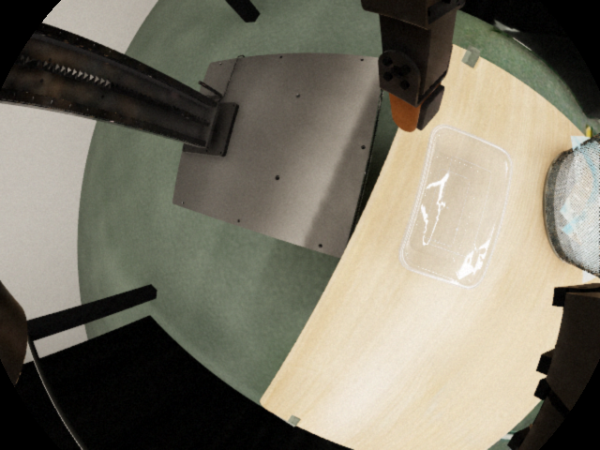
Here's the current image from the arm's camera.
Prompt: Let me check the distance from the dark grey mesh trash bin located at (548, 226) to the spot at pixel (380, 62). Give it in centimeters. A rough figure will do. Use a full sentence.
Response: The distance separating the dark grey mesh trash bin located at (548, 226) and the spot at pixel (380, 62) is roughly 38 centimeters.

Prompt: How much extra depth does the spot at pixel (251, 238) have over the dark grey mesh trash bin located at (548, 226) (centimeters)? A rough figure will do. Use a full sentence.
Response: The extra depth of the spot at pixel (251, 238) over the dark grey mesh trash bin located at (548, 226) is 87 centimeters.

Prompt: Compare the depth of the spot at pixel (234, 31) and the spot at pixel (380, 62); which is closer to the camera? Use a full sentence.
Response: Between the spot at pixel (234, 31) and the spot at pixel (380, 62), the one closer to the camera is the spot at pixel (380, 62).

Prompt: Tell me the distance from the viewpoint to the spot at pixel (213, 276). Give it in centimeters. A rough figure will do. Use a full sentence.
Response: The distance between the camera and the spot at pixel (213, 276) comes out to 116 centimeters.

